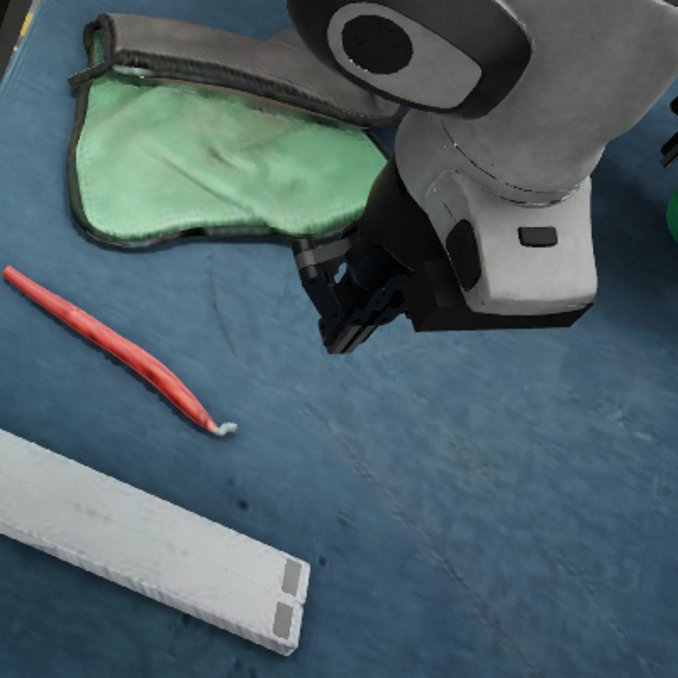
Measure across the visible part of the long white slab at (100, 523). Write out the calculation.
Physical span: about 6.0 cm
Endpoints: (81, 567), (119, 481)
Span in pixels = sqrt((119 - 81)^2 + (567 - 481)^2) = 94 px
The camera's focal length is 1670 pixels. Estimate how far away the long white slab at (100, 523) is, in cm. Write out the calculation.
Distance from the camera = focal length * physical span / span in pixels = 1670 * 6.0 / 94 = 106.6 cm
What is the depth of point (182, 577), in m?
1.014
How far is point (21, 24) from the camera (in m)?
1.658
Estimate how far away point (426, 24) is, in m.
0.707
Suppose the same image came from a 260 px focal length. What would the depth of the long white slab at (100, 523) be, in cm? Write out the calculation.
Distance from the camera = focal length * physical span / span in pixels = 260 * 6.0 / 94 = 16.6 cm
